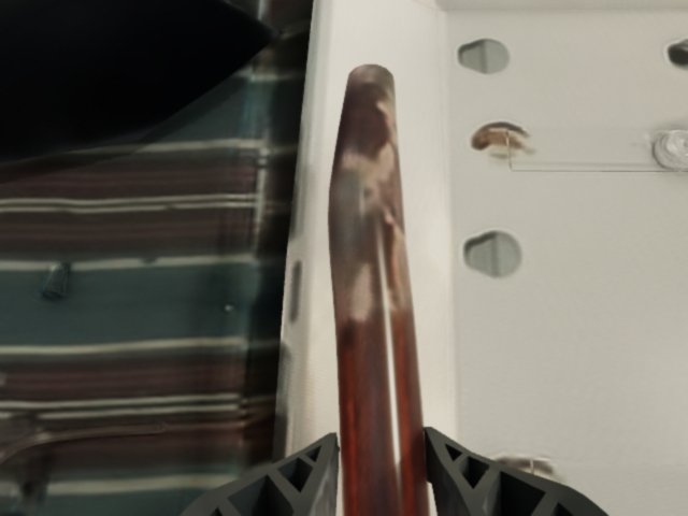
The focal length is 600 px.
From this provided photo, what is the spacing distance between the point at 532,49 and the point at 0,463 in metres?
0.236

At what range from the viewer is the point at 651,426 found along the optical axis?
173mm

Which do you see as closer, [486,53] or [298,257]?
[298,257]

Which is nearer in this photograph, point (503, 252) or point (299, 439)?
point (299, 439)

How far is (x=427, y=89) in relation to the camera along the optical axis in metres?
0.218

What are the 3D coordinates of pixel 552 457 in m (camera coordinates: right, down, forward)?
(0.060, 0.057, 0.171)

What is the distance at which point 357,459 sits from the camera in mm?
111

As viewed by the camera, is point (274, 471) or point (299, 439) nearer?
point (274, 471)

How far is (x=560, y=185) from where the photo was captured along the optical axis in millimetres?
203

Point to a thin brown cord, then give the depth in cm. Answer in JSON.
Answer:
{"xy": [125, 427], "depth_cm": 19.2}

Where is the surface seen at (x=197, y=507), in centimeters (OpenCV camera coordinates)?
(-1.9, 3.2, 7.6)

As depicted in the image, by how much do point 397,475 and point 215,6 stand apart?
171 millimetres

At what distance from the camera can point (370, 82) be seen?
143 millimetres

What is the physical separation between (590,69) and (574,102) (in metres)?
0.017

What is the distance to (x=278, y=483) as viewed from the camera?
0.284 feet

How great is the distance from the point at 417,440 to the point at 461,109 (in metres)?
0.140

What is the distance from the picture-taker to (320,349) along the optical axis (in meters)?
0.168

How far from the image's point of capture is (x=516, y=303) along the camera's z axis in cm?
18.9
